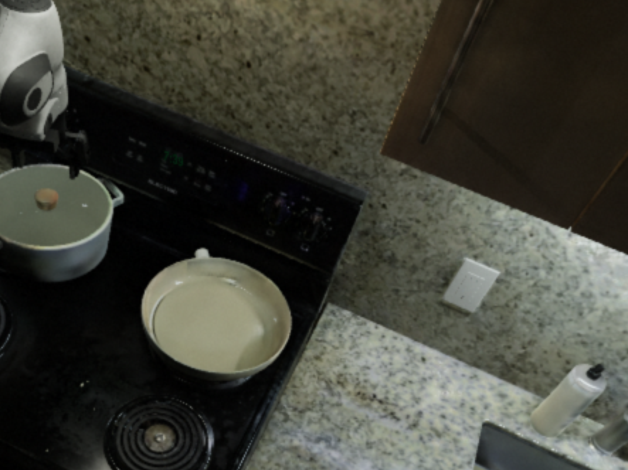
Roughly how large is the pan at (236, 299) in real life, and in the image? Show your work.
Real span ~ 29.0 cm
Opposite edges: (144, 292), (284, 345)
Apparent span = sqrt((284 - 144)**2 + (345 - 292)**2) = 150 px
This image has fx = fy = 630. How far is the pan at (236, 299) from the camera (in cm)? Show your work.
Depth = focal length * real span / apparent span = 630 * 29.0 / 150 = 121.8 cm
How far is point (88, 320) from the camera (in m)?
1.21
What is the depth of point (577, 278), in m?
1.15
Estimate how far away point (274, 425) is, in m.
1.20
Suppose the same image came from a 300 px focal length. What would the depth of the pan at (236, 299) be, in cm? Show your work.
Depth = focal length * real span / apparent span = 300 * 29.0 / 150 = 58.0 cm
